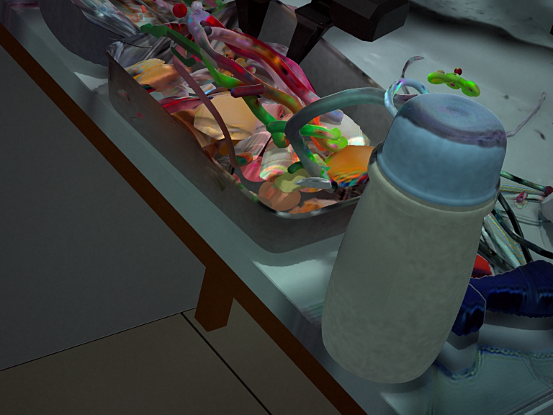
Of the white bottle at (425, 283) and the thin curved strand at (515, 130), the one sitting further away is the thin curved strand.
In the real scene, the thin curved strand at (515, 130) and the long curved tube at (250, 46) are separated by twenty-five centimetres, point to point.
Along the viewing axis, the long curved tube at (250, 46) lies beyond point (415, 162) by twenty-six centimetres.
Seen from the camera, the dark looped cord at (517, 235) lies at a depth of one hundred centimetres.
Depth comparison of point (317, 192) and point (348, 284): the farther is point (317, 192).
